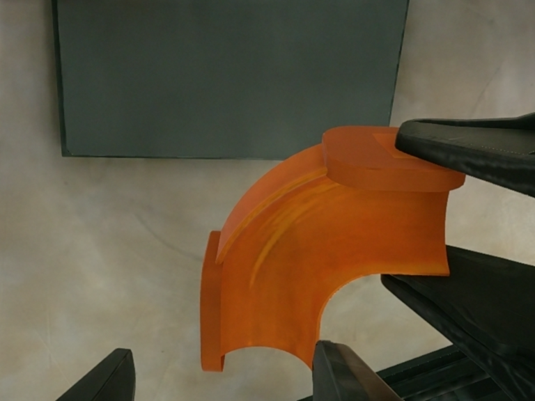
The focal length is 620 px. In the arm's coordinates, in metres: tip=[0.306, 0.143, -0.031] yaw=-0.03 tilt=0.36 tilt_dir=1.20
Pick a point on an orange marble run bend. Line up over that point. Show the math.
Orange marble run bend: at (283, 273)
Going straight down, the gripper lands at: (223, 269)
Gap right in the picture ≈ 0.016 m
Gap up in the picture ≈ -0.005 m
Picture right, in the arm's axes = (cos(yaw), sin(yaw)) = (cos(-0.03), sin(-0.03)) = (1.000, -0.030)
Picture up, in the arm's axes = (-sin(yaw), cos(yaw)) = (0.030, 1.000)
Move = gap right · picture right + gap up · picture up = 0.016 · (1.000, -0.030) + (-0.005) · (0.030, 1.000) = (0.016, -0.005) m
Goal = tip + move = (0.306, 0.143) + (0.016, -0.005) = (0.322, 0.138) m
Length of the move = √(0.016² + (-0.005)²) = 0.017 m
Already lined up (within 0.02 m)? 0.017 < 0.02, so yes
